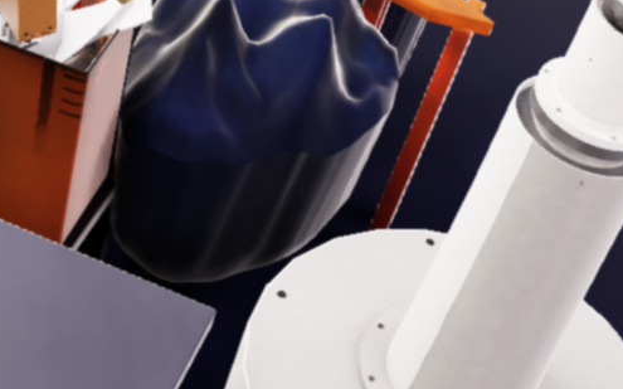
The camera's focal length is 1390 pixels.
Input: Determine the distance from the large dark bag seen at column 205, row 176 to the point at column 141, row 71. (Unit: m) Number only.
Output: 0.17
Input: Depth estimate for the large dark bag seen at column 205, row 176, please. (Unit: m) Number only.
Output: 1.82
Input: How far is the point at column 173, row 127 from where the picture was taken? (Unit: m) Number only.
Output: 1.77
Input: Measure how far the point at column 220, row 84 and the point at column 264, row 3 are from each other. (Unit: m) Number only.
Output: 0.20
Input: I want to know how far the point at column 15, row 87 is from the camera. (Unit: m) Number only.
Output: 1.61
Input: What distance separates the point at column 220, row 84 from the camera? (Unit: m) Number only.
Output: 1.82
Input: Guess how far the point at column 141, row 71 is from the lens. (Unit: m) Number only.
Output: 1.86
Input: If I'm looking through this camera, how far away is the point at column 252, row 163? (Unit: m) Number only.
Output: 1.83
